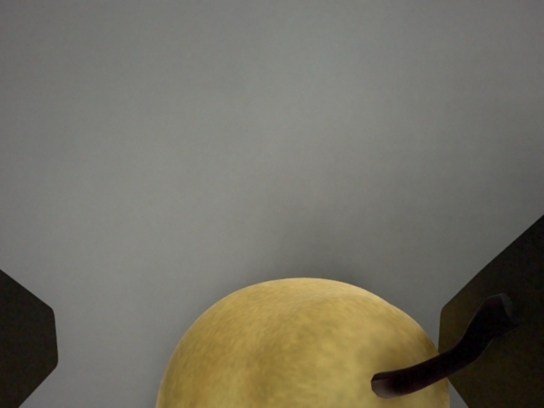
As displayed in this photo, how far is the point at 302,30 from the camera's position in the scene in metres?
0.204

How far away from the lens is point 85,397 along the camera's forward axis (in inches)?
5.46

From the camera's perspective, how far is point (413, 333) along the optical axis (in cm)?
7.0

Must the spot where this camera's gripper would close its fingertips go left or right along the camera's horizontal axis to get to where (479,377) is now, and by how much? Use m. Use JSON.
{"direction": "right", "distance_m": 0.037}

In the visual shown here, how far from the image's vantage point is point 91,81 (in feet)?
0.634

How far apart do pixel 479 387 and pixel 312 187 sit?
111mm

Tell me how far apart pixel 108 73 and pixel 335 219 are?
4.94 inches

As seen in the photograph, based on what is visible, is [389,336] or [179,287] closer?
[389,336]

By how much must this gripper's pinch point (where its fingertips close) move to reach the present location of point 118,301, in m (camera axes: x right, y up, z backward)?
(-0.051, -0.010, -0.071)

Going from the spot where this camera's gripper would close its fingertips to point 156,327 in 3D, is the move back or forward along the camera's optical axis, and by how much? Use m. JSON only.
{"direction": "forward", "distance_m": 0.067}

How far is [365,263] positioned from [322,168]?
0.141ft

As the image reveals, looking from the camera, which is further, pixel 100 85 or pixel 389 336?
pixel 100 85

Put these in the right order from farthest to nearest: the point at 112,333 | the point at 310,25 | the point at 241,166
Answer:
the point at 310,25 > the point at 241,166 > the point at 112,333

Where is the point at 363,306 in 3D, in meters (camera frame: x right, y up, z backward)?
(0.016, -0.018, -0.072)

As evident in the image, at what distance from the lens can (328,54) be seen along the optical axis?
19.7cm

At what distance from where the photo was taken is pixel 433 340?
14.4cm

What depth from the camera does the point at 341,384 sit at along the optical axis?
62mm

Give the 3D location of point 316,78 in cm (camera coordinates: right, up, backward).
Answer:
(2.0, 5.8, -19.2)

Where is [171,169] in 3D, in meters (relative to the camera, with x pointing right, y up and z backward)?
(-0.042, 0.014, -0.173)

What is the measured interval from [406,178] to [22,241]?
0.505 feet

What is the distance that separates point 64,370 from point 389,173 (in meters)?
0.141

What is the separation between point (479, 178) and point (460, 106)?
3.6 centimetres

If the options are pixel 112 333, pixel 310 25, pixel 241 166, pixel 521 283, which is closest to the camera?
pixel 521 283

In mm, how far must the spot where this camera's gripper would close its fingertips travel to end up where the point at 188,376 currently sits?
21

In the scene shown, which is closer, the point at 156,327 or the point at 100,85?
the point at 156,327

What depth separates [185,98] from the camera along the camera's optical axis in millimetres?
188

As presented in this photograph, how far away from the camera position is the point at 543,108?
0.183m
